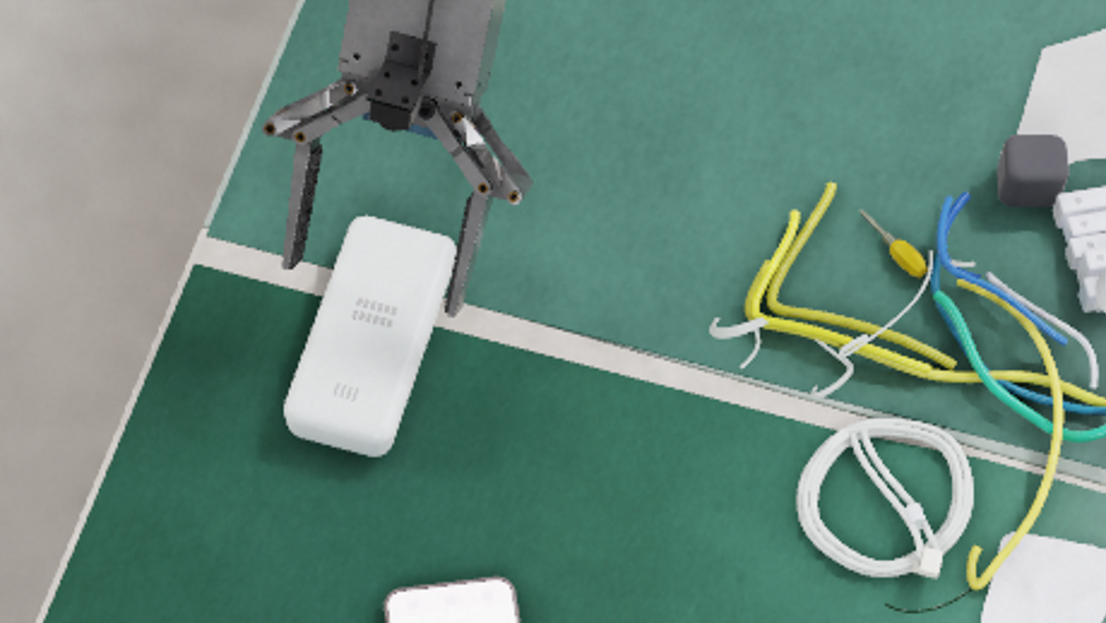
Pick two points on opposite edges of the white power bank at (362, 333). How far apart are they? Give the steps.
Real size ≈ 6.8 cm
Opposite edges: (317, 317), (422, 354)
Size in the image = √((422 − 317)² + (354 − 317)²) = 111 px
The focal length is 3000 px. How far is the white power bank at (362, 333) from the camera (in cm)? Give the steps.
Depth = focal length × real size ÷ size in the image = 3000 × 6.8 ÷ 111 = 183.8 cm
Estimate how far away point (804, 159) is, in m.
1.906
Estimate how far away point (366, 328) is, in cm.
181.4
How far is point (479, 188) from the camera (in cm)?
172.8
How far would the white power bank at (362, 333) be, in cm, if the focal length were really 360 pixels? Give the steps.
Depth = focal length × real size ÷ size in the image = 360 × 6.8 ÷ 111 = 22.1 cm
